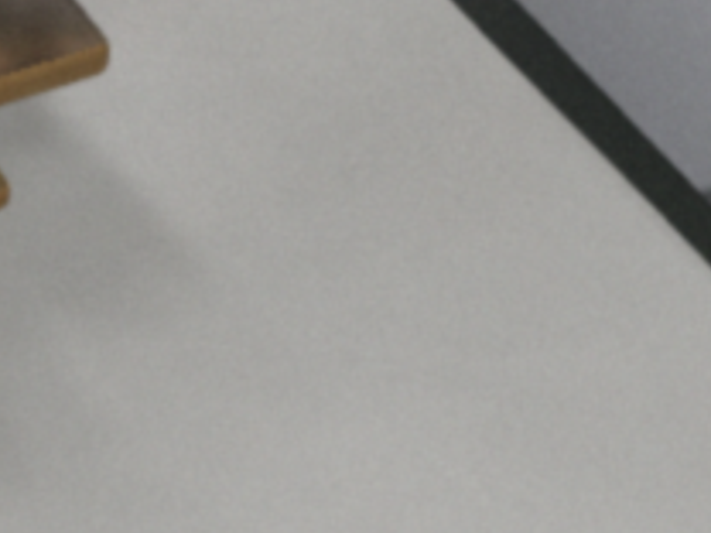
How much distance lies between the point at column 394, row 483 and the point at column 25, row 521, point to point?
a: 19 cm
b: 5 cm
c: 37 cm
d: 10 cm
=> d
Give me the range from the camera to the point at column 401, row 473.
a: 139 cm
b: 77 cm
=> a
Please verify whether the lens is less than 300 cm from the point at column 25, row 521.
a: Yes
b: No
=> a
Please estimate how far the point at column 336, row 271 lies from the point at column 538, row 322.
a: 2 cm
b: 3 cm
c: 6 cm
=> c
